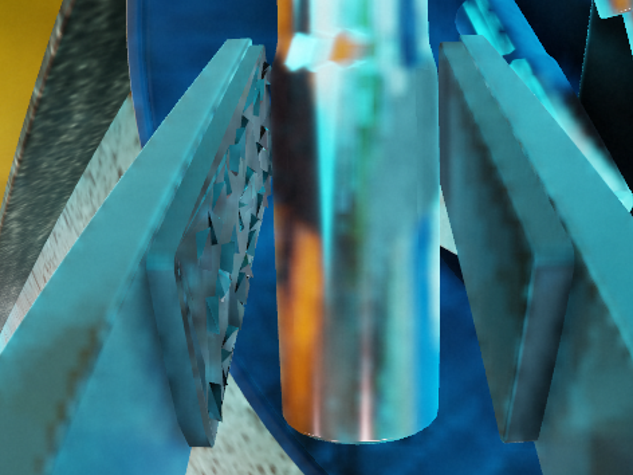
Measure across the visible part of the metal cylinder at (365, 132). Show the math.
Physical size ≈ 2.2 cm
Opposite edges: (270, 134), (438, 131)
Size in the image = √((438 − 270)² + (134 − 131)²) = 168 px
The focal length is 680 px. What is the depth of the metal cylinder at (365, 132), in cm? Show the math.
Depth = focal length × physical size / size in the image = 680 × 2.2 / 168 = 8.9 cm
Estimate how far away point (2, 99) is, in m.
0.374
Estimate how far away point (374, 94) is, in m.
0.081
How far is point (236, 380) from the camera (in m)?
0.224
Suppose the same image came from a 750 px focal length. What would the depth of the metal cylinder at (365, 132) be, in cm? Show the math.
Depth = focal length × physical size / size in the image = 750 × 2.2 / 168 = 9.8 cm
